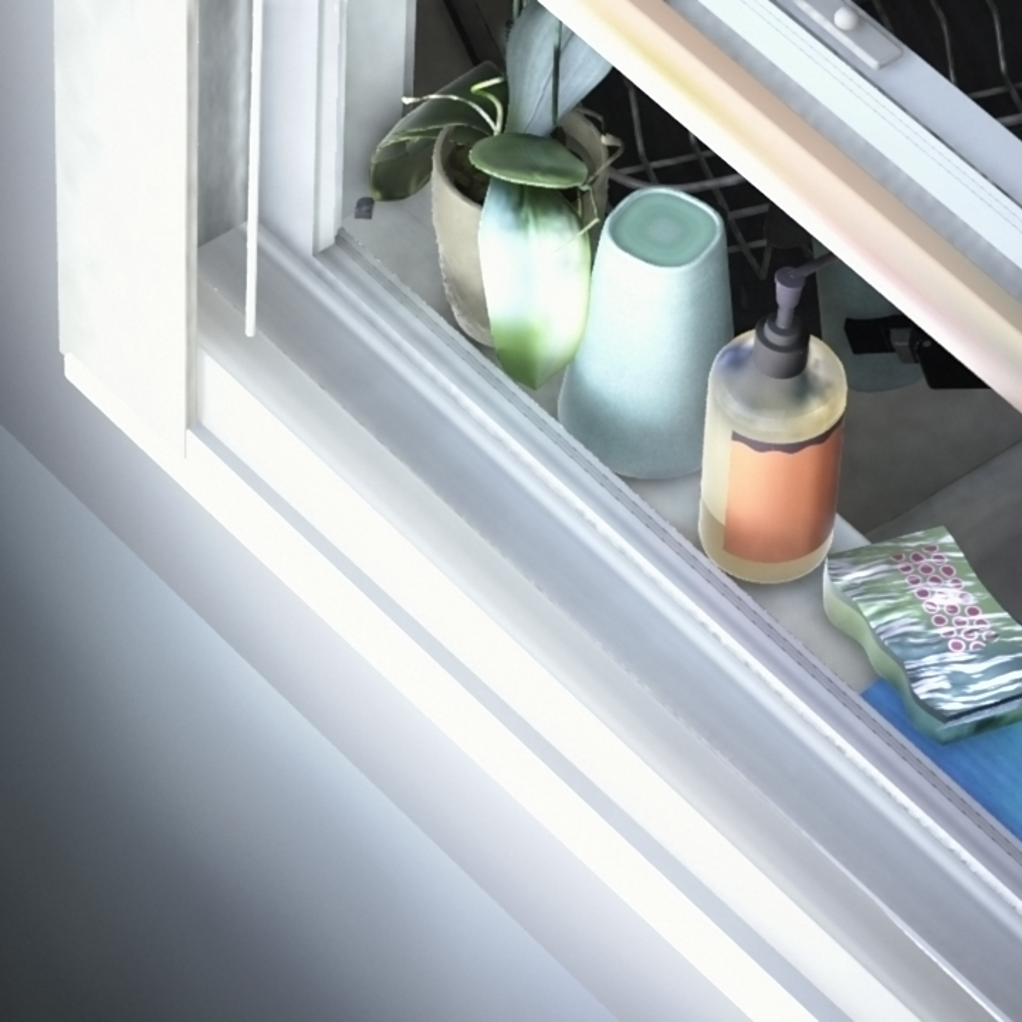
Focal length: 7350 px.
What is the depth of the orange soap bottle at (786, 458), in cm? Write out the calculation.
Actual size: about 6.5 cm
Endpoints: (702, 451), (840, 464)
Size in pixels = sqrt((840 - 702)^2 + (464 - 451)^2) = 139 px
Distance = focal length * actual size / size in pixels = 7350 * 6.5 / 139 = 343.7 cm
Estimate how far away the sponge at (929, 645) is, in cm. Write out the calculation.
Actual size: about 6.6 cm
Endpoints: (886, 679), (992, 596)
Size in pixels = sqrt((992 - 886)^2 + (679 - 596)^2) = 135 px
Distance = focal length * actual size / size in pixels = 7350 * 6.6 / 135 = 359.3 cm
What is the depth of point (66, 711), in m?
3.953
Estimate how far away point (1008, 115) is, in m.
4.087
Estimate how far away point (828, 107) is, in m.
3.078
